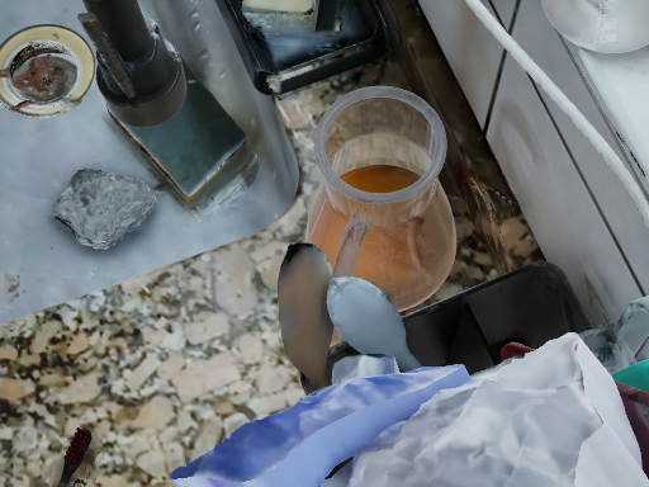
Q: Tell me the distance from the viewpoint to the white hose at (x=642, y=207). Answer in m.
A: approx. 0.706m
Q: Tell me the distance from the viewpoint to the black soap dish at (x=269, y=69). Answer in m.
A: approx. 1.039m
Q: Tell me the distance from the viewpoint to the orange juice jug at (x=360, y=151). Answer in m.
A: approx. 0.921m
